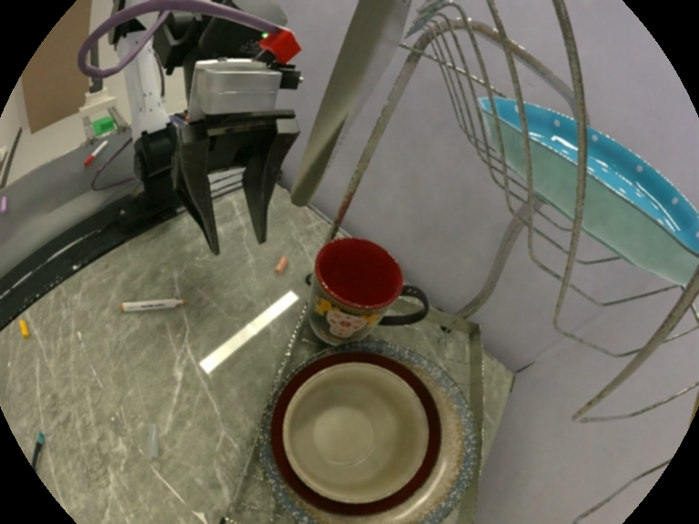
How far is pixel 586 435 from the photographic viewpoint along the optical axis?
19.4cm

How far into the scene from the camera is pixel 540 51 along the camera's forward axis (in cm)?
20.0

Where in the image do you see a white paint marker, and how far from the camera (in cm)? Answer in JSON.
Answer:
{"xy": [174, 303], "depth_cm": 31.5}

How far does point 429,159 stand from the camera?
0.39m

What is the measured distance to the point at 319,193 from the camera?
57.3 centimetres

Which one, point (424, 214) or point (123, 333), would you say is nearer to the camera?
point (123, 333)

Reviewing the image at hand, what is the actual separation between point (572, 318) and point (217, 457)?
1.959ft

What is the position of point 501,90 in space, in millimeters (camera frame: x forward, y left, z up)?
(267, -215, 242)

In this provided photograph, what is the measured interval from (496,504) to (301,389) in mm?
381

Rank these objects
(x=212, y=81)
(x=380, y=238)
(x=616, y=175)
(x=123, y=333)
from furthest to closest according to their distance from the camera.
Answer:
1. (x=380, y=238)
2. (x=123, y=333)
3. (x=616, y=175)
4. (x=212, y=81)

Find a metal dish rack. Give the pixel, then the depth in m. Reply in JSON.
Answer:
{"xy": [311, 160], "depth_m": 0.020}

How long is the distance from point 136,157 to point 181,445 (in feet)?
1.38

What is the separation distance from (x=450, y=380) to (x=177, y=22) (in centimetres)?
52.1

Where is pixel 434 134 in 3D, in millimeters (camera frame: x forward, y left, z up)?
(364, -135, 203)

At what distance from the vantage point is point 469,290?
465 mm

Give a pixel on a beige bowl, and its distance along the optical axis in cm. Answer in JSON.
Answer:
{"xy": [344, 450], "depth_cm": 24.5}

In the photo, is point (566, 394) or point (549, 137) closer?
point (549, 137)

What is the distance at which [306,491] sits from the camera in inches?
7.59

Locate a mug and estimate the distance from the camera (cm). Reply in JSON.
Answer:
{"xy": [349, 267], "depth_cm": 36.7}

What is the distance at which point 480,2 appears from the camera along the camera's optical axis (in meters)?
0.20

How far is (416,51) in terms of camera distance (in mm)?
161
